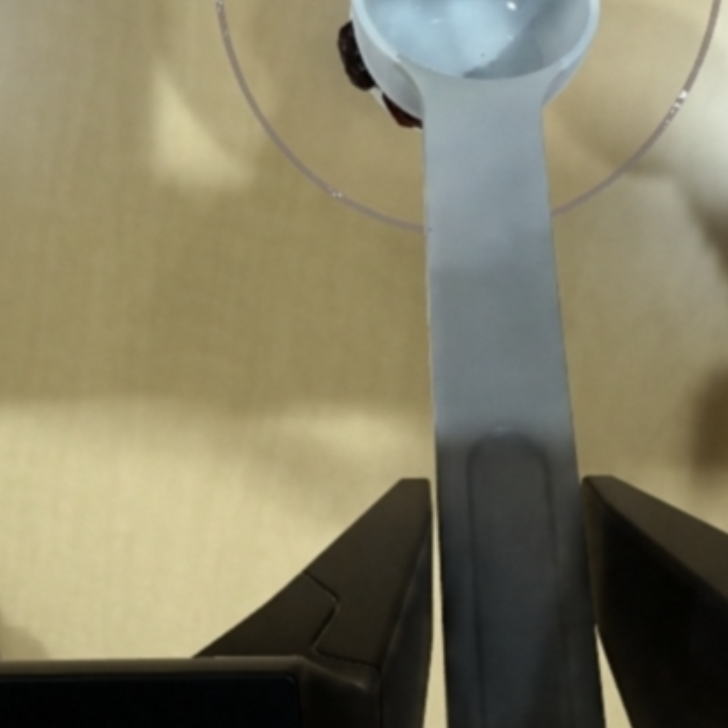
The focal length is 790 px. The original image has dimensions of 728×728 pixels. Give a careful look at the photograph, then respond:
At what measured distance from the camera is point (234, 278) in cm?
22.7

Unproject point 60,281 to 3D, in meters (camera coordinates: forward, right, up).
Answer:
(0.232, -0.086, 0.023)

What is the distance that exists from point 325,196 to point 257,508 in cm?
9.8

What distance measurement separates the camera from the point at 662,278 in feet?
0.705

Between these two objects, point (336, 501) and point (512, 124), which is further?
point (336, 501)

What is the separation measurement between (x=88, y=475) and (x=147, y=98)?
0.114m

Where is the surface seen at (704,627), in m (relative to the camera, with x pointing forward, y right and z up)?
(0.069, 0.031, -0.024)

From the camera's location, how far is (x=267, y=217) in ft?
0.725

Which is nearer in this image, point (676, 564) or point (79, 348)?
point (676, 564)

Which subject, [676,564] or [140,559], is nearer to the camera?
[676,564]

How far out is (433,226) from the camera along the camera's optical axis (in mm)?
118

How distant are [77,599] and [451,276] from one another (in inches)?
7.99

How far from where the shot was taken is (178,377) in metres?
0.237

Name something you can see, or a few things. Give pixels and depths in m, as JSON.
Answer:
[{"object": "grey spoon", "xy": [529, 697], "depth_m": 0.092}]

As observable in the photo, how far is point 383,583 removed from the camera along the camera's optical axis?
72 mm

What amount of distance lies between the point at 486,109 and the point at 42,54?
0.463 ft

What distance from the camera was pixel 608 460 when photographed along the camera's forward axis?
0.232 m

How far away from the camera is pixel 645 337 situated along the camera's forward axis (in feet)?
0.722
